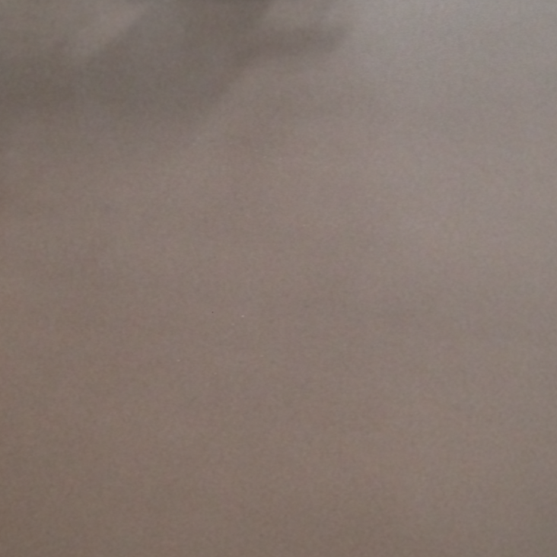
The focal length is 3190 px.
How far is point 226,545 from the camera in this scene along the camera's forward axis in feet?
4.862

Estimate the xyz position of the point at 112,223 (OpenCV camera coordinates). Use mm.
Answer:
(-96, -32, 1850)

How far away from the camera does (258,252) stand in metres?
1.813

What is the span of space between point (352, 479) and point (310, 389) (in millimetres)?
105

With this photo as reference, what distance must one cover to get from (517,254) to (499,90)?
28.3 cm

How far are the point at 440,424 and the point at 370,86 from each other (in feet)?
1.687

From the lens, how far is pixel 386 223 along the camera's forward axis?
1.858 meters

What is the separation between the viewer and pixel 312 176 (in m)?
1.927

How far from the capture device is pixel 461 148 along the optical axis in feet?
6.482

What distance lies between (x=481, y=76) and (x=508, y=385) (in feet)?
1.605

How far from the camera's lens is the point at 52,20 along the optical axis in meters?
2.197

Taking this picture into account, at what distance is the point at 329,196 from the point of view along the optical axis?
6.220 ft

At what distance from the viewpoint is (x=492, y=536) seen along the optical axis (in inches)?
58.87

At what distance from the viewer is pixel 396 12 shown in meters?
2.226

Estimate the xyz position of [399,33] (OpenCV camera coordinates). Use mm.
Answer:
(83, -168, 2184)

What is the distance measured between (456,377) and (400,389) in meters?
0.033

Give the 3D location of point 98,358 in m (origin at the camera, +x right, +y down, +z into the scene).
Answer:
(-0.094, 0.042, 1.673)

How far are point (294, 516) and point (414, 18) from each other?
30.20 inches
